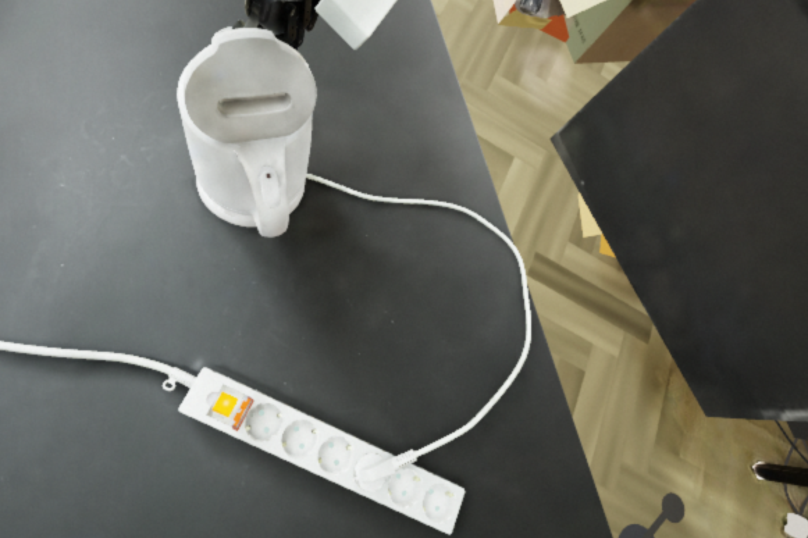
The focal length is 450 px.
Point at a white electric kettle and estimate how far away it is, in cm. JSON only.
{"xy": [220, 91], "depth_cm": 35.3}
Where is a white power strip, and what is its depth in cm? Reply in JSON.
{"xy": [289, 428], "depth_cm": 49.4}
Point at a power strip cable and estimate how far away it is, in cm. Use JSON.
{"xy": [111, 356], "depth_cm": 47.7}
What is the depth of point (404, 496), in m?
0.50
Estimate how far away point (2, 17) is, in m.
0.57
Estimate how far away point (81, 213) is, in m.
0.53
